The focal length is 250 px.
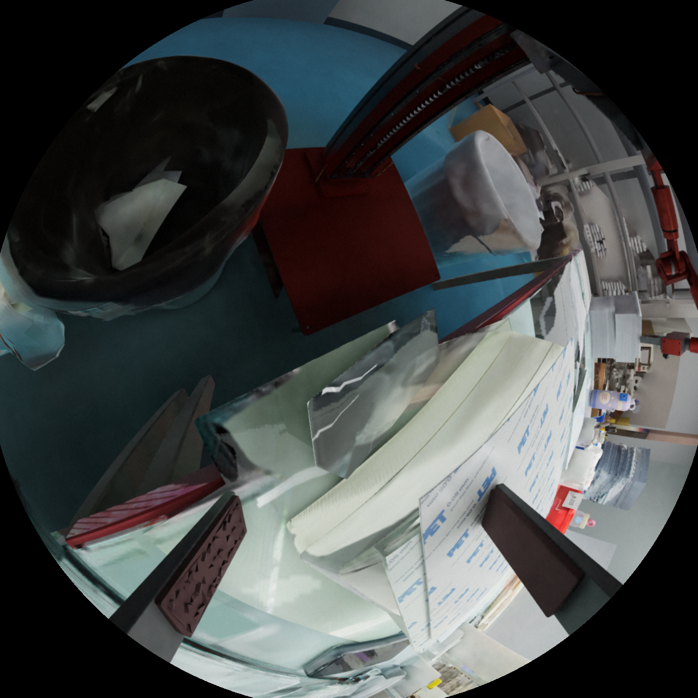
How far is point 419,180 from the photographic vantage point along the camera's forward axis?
2.697 feet

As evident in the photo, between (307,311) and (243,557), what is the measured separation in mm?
575

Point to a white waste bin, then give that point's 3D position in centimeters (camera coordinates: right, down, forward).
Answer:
[465, 224], at (41.7, -44.4, 74.5)

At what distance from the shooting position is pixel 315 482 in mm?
113

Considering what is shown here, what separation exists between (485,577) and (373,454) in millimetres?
123

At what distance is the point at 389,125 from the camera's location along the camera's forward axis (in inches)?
16.59

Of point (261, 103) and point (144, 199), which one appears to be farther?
point (144, 199)

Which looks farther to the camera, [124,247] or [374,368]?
[124,247]

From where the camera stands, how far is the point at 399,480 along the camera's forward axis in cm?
10.2

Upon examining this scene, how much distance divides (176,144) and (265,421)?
0.72 m

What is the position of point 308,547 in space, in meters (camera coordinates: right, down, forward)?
(-0.018, 0.089, 0.086)

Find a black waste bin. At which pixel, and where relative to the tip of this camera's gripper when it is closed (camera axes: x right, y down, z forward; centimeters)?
[191,185], offset (-45.1, -52.2, 42.0)

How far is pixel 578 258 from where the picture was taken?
47.6cm

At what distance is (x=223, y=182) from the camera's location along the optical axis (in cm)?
46.6

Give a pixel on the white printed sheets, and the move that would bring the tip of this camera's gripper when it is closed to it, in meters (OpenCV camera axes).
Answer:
(449, 506), offset (0.024, -0.015, -0.013)

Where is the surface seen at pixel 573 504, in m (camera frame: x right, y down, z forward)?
(0.592, 0.411, 0.371)

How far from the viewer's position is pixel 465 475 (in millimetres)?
65

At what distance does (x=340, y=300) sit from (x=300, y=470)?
0.59m

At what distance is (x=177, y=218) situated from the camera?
1.630 ft

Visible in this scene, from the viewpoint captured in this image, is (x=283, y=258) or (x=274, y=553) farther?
(x=283, y=258)
